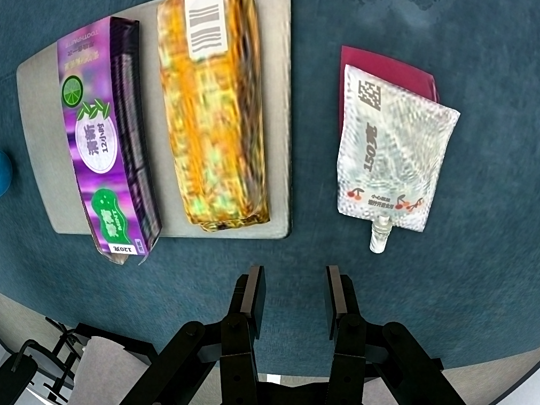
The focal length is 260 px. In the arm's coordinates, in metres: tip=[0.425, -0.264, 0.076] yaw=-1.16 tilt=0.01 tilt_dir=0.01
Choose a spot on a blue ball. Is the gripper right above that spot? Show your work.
Blue ball: pixel (7, 168)
Going straight down, the gripper lands at: (296, 205)
Gap right in the image ~ -0.362 m
Gap up in the image ~ 0.079 m
Image right, in the arm's axes = (cos(yaw), sin(yaw)) = (cos(-1.16), sin(-1.16)) = (0.399, -0.917)
Image up, in the arm's axes = (-sin(yaw), cos(yaw)) = (0.917, 0.399)
Move = gap right * image right + gap up * image up = -0.362 * (0.399, -0.917) + 0.079 * (0.917, 0.399) = (-0.072, 0.363) m
Goal = tip + move = (0.425, -0.264) + (-0.072, 0.363) = (0.353, 0.099) m
Distance to move = sqrt((-0.072)**2 + 0.363**2) = 0.370 m
Lined up (within 0.02 m)? 0.370 >= 0.02, so no
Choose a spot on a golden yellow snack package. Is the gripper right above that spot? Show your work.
Golden yellow snack package: pixel (187, 24)
Going straight down, the gripper lands at: (296, 205)
Gap right in the image ~ -0.060 m
Gap up in the image ~ 0.147 m
Image right, in the arm's axes = (cos(yaw), sin(yaw)) = (cos(-1.16), sin(-1.16)) = (0.399, -0.917)
Image up, in the arm's axes = (-sin(yaw), cos(yaw)) = (0.917, 0.399)
Move = gap right * image right + gap up * image up = -0.060 * (0.399, -0.917) + 0.147 * (0.917, 0.399) = (0.111, 0.114) m
Goal = tip + move = (0.425, -0.264) + (0.111, 0.114) = (0.536, -0.150) m
Distance to move = sqrt(0.111**2 + 0.114**2) = 0.159 m
Lined up (within 0.02 m)? 0.159 >= 0.02, so no
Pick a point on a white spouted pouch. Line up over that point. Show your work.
White spouted pouch: pixel (393, 105)
Going straight down, the gripper lands at: (296, 205)
Gap right in the image ~ 0.064 m
Gap up in the image ~ 0.093 m
Image right, in the arm's axes = (cos(yaw), sin(yaw)) = (cos(-1.16), sin(-1.16)) = (0.399, -0.917)
Image up, in the arm's axes = (-sin(yaw), cos(yaw)) = (0.917, 0.399)
Move = gap right * image right + gap up * image up = 0.064 * (0.399, -0.917) + 0.093 * (0.917, 0.399) = (0.111, -0.022) m
Goal = tip + move = (0.425, -0.264) + (0.111, -0.022) = (0.536, -0.286) m
Distance to move = sqrt(0.111**2 + (-0.022)**2) = 0.113 m
Lined up to begin with (within 0.02 m)? 0.113 >= 0.02, so no
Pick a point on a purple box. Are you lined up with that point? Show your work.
Purple box: pixel (86, 103)
Going straight down, the gripper lands at: (296, 205)
Gap right in the image ~ -0.144 m
Gap up in the image ~ 0.113 m
Image right, in the arm's axes = (cos(yaw), sin(yaw)) = (cos(-1.16), sin(-1.16)) = (0.399, -0.917)
Image up, in the arm's axes = (-sin(yaw), cos(yaw)) = (0.917, 0.399)
Move = gap right * image right + gap up * image up = -0.144 * (0.399, -0.917) + 0.113 * (0.917, 0.399) = (0.046, 0.177) m
Goal = tip + move = (0.425, -0.264) + (0.046, 0.177) = (0.471, -0.087) m
Distance to move = sqrt(0.046**2 + 0.177**2) = 0.183 m
Lined up (within 0.02 m)? 0.183 >= 0.02, so no
